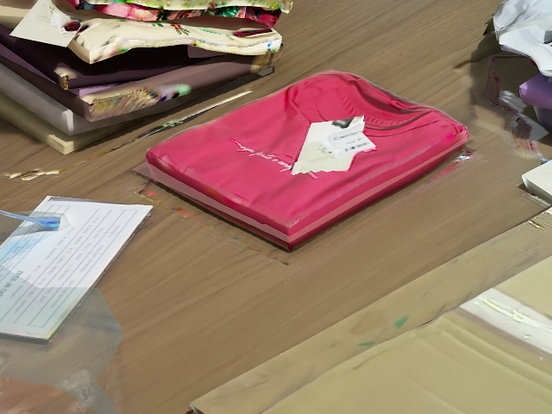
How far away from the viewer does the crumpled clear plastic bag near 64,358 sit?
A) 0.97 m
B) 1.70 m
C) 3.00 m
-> B
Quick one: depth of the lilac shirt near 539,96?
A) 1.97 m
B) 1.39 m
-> A
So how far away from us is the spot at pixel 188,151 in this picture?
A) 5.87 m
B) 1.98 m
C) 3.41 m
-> B
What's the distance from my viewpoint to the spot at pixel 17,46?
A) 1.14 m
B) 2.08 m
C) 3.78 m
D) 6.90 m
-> B
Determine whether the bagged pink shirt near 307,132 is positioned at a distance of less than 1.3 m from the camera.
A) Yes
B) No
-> B
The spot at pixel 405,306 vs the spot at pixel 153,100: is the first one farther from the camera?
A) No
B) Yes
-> A
